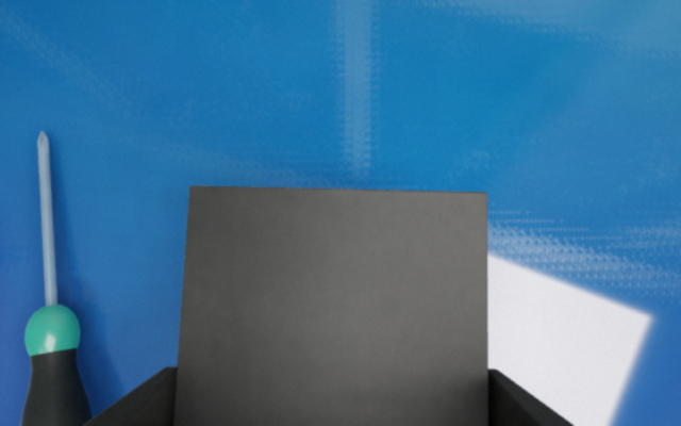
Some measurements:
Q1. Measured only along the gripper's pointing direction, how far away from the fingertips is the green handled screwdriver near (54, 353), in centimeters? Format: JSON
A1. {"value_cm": 5.2}

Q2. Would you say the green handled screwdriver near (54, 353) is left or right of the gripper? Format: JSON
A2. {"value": "left"}

